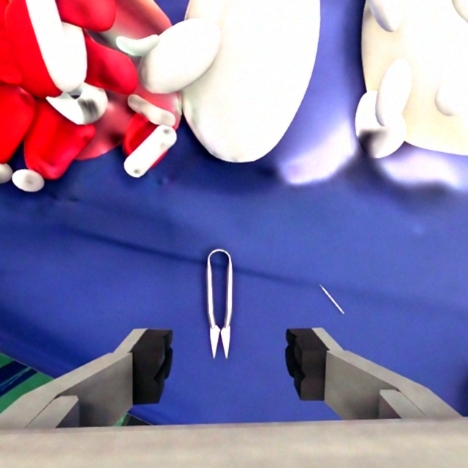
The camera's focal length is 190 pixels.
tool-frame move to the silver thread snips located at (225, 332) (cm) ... left 0.2 / down 4.2 / forward 8.2
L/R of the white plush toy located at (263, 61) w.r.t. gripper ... right
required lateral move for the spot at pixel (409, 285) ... right
